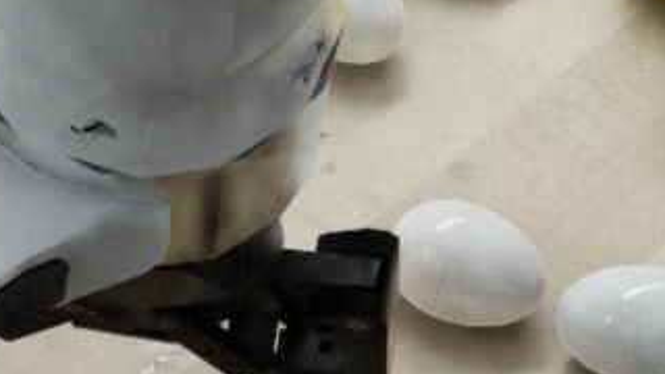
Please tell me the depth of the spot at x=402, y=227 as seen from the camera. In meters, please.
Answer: It's 0.864 m away.
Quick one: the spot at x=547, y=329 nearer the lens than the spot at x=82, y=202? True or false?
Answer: false
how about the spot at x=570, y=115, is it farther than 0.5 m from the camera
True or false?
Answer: true
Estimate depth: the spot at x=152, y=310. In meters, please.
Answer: Around 0.610 m.
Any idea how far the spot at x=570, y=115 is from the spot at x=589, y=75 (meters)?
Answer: That's roughly 0.026 m.
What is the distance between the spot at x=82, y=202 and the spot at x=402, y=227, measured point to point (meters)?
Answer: About 0.378 m apart.
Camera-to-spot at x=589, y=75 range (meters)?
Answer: Close to 0.976 m.
